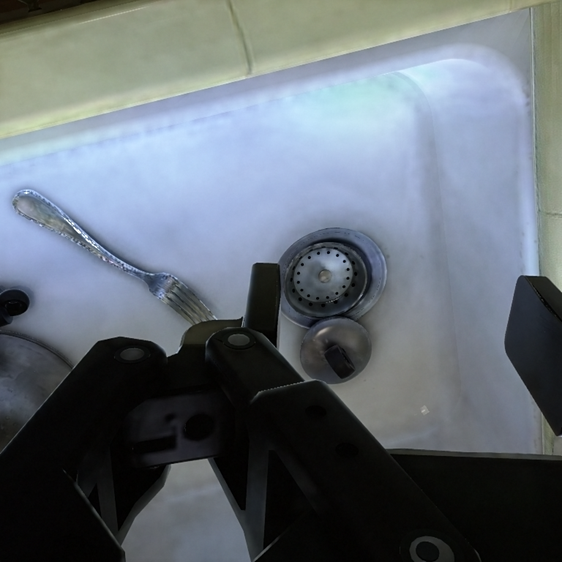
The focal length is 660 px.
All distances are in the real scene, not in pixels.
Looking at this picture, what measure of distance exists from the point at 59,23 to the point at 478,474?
13.25 inches

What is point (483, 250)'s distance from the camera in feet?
1.813

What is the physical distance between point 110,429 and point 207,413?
0.072ft

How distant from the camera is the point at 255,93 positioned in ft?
1.340

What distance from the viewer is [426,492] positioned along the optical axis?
0.090m

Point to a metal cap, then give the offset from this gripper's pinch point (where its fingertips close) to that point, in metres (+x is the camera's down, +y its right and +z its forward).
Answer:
[350,352], offset (0.069, 0.042, 0.500)

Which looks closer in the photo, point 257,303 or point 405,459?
point 405,459

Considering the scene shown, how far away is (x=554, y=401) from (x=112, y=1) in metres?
0.311

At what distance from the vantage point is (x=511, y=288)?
523 millimetres

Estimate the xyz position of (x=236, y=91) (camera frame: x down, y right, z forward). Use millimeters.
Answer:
(-117, -27, 406)

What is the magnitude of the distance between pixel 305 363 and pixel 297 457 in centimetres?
59.0

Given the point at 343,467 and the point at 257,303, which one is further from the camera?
the point at 257,303

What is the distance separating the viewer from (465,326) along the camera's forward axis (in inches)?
25.35

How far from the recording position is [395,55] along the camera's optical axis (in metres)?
0.408

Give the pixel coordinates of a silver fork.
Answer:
[34,213]

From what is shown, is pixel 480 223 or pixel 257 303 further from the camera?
pixel 480 223

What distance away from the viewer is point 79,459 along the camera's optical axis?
8.9 cm

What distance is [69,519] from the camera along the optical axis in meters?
0.078

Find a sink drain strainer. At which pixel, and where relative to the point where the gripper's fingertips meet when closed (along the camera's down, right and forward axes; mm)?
[326, 271], offset (-13, 16, 491)

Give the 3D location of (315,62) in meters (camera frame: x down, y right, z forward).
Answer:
(-0.134, 0.021, 0.404)
